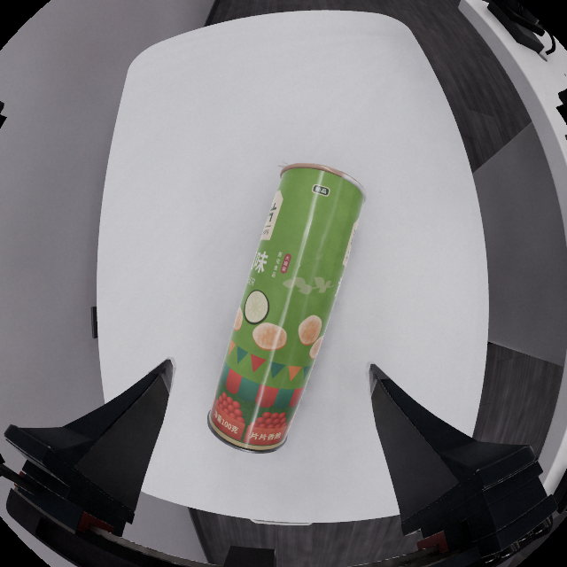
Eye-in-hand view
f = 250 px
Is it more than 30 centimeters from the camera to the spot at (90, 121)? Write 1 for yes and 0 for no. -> 1
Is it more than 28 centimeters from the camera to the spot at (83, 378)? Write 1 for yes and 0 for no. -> 1
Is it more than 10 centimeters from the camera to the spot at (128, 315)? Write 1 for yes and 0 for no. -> 1
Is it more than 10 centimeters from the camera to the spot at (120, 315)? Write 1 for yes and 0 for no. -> 1
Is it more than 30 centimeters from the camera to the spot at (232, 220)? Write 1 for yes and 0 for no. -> 0
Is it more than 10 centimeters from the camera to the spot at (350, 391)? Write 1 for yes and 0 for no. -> 1
